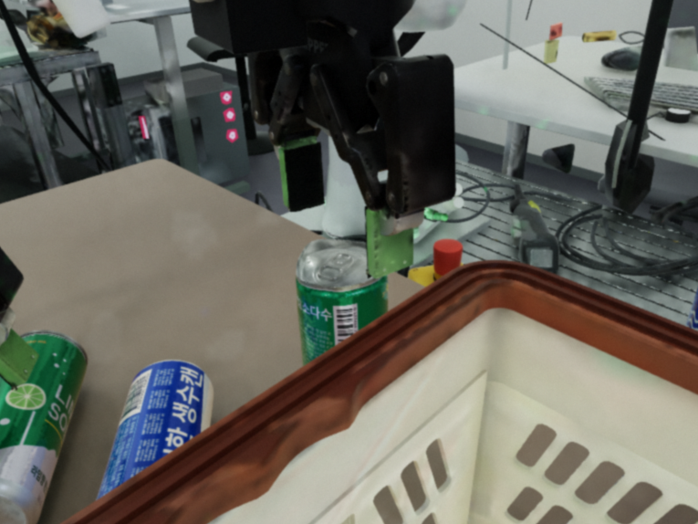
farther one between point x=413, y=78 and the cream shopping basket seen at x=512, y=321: point x=413, y=78
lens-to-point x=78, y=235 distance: 653 mm
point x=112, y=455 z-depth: 335 mm
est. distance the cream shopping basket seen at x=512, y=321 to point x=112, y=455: 254 mm
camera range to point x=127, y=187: 760 mm
